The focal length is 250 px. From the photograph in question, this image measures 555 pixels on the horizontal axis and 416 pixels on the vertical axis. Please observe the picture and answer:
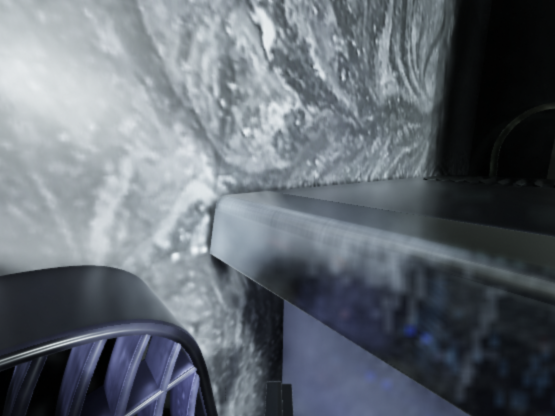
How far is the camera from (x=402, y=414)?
0.110 m

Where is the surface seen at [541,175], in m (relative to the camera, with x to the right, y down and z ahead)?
(0.419, -0.052, 0.385)

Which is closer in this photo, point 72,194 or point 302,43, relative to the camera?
point 72,194

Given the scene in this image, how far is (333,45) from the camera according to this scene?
0.533 ft

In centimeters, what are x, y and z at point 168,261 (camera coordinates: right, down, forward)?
(-4.9, 2.4, 11.2)

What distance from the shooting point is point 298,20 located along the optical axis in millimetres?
140

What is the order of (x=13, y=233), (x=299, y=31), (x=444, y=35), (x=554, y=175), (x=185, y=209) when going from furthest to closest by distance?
(x=554, y=175) > (x=444, y=35) > (x=299, y=31) > (x=185, y=209) > (x=13, y=233)

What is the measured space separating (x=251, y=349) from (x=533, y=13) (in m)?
0.598

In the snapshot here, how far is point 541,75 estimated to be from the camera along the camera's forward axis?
1.210ft

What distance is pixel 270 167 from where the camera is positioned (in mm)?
143

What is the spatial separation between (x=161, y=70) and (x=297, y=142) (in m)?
0.082

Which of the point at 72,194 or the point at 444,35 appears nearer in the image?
the point at 72,194

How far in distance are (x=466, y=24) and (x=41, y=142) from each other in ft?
1.573

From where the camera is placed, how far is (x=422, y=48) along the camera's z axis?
252mm

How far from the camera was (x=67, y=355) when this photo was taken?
90mm

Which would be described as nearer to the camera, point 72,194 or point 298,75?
point 72,194

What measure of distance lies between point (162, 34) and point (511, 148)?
0.537 meters

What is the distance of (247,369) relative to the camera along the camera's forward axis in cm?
15.5

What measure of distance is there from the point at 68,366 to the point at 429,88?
361 mm

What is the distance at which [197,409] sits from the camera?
0.091m

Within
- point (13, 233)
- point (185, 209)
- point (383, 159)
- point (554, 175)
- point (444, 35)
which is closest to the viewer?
point (13, 233)

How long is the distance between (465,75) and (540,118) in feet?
0.468

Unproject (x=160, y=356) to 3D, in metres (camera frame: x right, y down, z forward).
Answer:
(-0.035, 0.044, 0.074)
